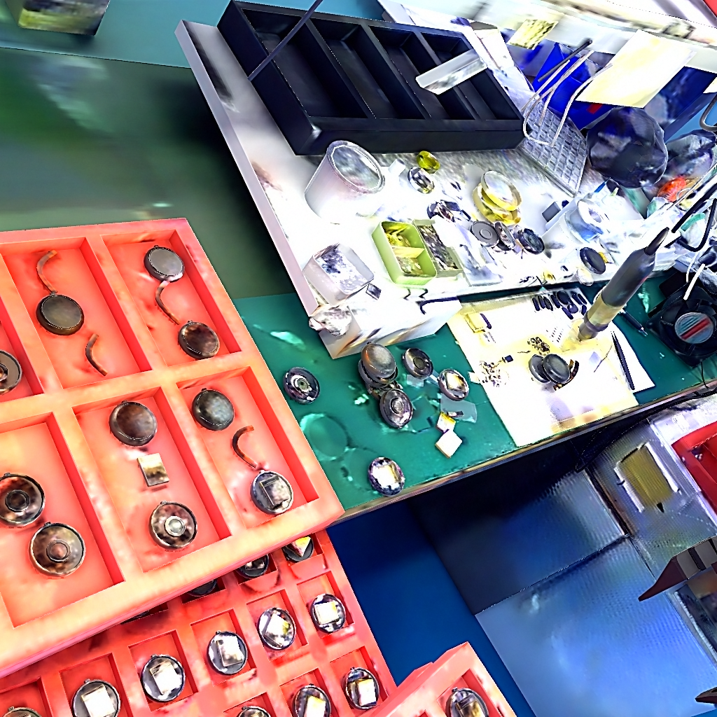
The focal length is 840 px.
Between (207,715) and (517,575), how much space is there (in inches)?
43.09

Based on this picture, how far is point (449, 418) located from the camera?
41.42 inches

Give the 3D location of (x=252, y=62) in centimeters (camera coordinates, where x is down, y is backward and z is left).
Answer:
(-37.7, -107.5, 13.5)

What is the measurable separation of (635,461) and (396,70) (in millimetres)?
834

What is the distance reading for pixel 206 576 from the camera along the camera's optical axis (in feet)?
2.371

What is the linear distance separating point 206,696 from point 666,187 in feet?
4.063

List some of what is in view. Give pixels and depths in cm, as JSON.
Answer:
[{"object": "watch", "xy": [385, 472], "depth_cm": 93.2}, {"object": "electric screwdriver", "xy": [608, 301], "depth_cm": 118.9}, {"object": "white roll", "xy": [585, 226], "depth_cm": 120.9}]

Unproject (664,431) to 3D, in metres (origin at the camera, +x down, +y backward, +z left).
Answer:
(0.134, -1.544, -0.561)

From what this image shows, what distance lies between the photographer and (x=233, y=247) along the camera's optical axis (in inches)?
39.85

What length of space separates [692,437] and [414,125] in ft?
2.591

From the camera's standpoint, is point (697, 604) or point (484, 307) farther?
point (697, 604)

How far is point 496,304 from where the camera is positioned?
1.257 meters

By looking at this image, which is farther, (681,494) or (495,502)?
(495,502)

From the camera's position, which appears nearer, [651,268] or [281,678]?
[281,678]

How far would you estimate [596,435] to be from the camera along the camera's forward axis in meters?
1.579

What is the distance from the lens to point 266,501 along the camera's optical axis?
0.814m

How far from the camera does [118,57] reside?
108.5 cm

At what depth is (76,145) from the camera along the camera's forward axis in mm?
961
